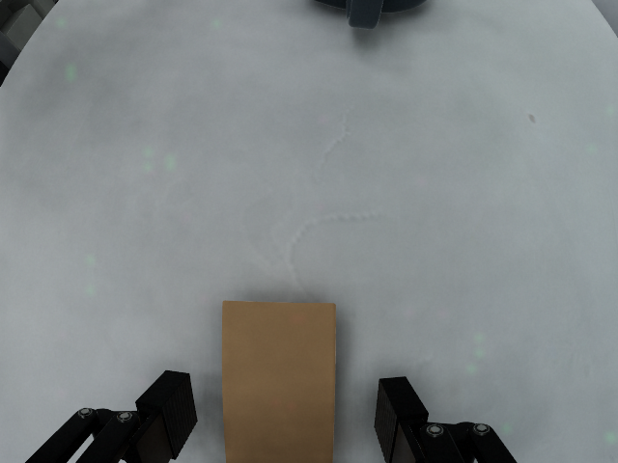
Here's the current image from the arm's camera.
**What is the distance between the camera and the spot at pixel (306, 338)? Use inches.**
2.8in

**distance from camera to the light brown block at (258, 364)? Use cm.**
6.9cm

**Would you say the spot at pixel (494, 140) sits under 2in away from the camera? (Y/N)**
N

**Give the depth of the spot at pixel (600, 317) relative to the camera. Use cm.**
9.5cm

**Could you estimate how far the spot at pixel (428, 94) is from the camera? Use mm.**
120mm

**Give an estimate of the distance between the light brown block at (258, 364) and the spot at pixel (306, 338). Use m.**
0.014m

